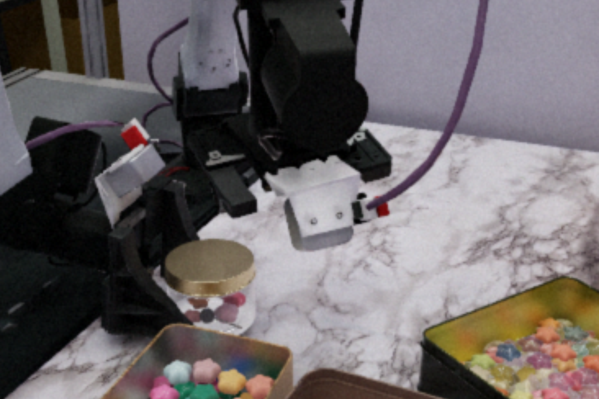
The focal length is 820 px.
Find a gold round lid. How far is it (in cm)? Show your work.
Pixel: (192, 273)
Endpoints: (165, 268), (254, 268)
Size in the image = 254 − 165 = 89 px
Real size ≈ 8.0 cm
Distance from the camera = focal length × real size ÷ size in the image = 820 × 8.0 ÷ 89 = 73.7 cm
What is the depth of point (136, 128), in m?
0.731
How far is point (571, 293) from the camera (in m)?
0.728
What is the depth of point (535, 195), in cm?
98.8
